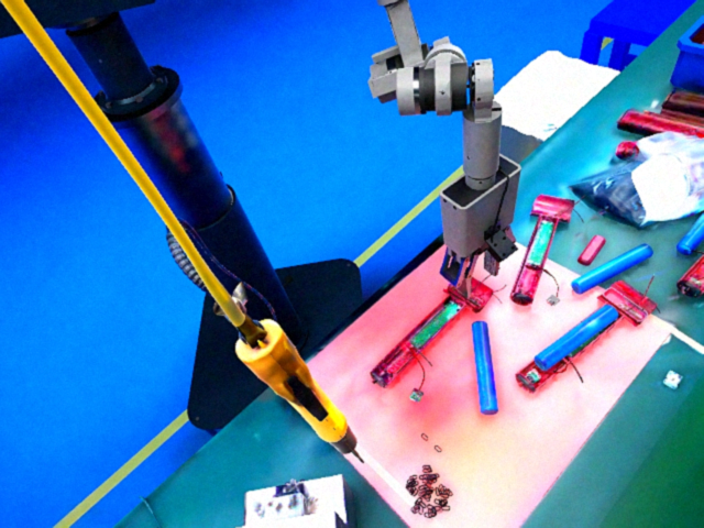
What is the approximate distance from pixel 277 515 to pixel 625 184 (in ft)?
2.548

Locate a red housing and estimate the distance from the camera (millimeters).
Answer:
[413,350], 767 millimeters

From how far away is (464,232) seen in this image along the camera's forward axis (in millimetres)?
594

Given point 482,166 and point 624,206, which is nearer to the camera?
point 482,166

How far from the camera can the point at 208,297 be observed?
1.650 metres

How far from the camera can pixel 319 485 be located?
604mm

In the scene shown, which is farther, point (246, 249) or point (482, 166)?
point (246, 249)

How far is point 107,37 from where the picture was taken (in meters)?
0.747

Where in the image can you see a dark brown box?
(675, 99)

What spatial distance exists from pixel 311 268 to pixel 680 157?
3.575 feet

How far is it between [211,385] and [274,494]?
2.932ft

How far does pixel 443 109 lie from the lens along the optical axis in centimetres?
48.3

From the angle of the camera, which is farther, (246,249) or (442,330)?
(246,249)

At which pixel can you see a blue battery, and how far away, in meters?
(488, 404), 0.681 meters

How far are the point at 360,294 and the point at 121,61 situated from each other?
3.129 feet

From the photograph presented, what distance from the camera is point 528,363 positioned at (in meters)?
0.714

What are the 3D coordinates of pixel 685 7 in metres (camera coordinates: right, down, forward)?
(1.182, -0.909, 1.752)

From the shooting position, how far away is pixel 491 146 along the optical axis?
0.522m

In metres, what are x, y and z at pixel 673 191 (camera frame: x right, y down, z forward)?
(0.516, -0.116, 0.794)

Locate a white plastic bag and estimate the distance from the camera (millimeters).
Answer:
(677, 163), 783 millimeters

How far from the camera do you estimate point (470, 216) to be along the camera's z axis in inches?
22.66
